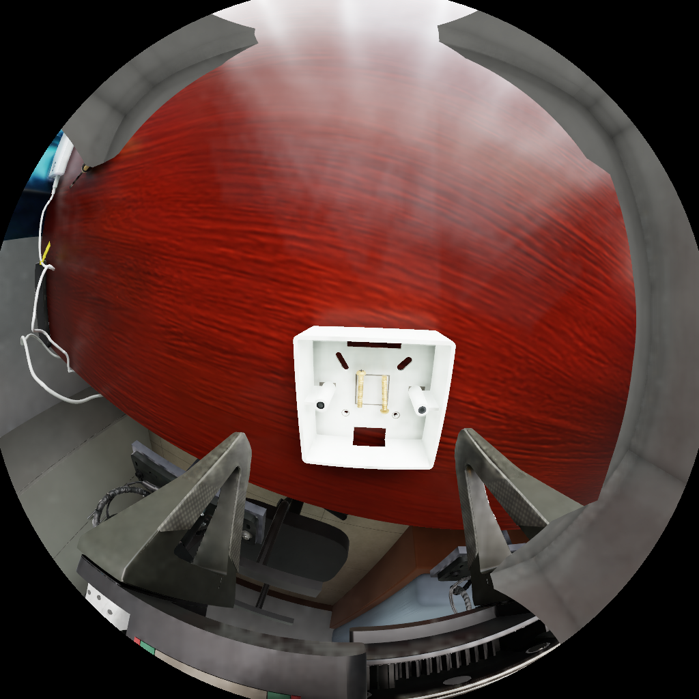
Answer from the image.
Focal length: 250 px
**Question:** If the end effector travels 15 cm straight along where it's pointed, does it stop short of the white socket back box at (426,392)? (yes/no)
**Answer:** No

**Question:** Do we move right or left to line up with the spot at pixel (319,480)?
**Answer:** Relative to my fingers, the spot at pixel (319,480) is on my left.

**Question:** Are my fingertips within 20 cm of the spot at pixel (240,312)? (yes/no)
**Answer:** Yes

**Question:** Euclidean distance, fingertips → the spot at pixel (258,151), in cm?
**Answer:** The Euclidean distance from the gripper fingertips to the spot at pixel (258,151) is 20.1 cm.

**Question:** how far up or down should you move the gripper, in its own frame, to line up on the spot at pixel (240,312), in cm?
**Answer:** The up/down offset of the spot at pixel (240,312) from the tool axis, in the tool frame, is 1.9 cm up.

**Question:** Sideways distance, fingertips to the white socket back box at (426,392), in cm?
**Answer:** To line the gripper up with the white socket back box at (426,392), it needs to move 5.2 cm to the right.

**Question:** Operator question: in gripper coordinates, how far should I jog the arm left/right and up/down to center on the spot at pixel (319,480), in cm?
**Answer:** The in-plane displacement from the gripper axis to the spot at pixel (319,480) amounts to 2.8 cm to the left and 12.1 cm down.

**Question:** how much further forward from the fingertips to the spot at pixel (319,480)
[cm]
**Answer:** Moving straight along its axis, the tool tip reaches the level of the spot at pixel (319,480) after 4.8 cm.

